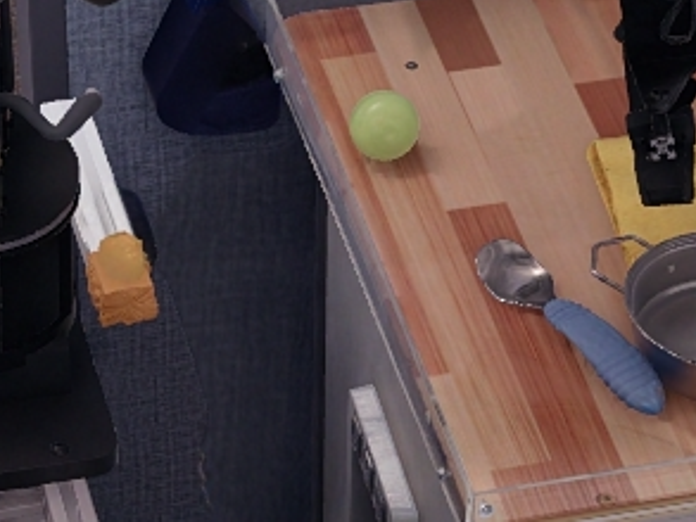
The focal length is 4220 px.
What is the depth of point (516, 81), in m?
2.142
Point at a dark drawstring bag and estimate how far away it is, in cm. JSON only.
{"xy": [222, 69], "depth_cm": 218.4}
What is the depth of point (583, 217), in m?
2.056
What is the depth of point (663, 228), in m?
2.039
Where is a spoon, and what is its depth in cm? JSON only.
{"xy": [511, 285], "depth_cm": 201.2}
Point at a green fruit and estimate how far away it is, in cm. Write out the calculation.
Position in the image: (381, 136)
Endpoints: (359, 100), (408, 149)
Span in the image = √((408 − 359)² + (149 − 100)²) = 69 px
Real span ≈ 3.4 cm
Depth = focal length × real span / span in the image = 4220 × 3.4 / 69 = 207.9 cm
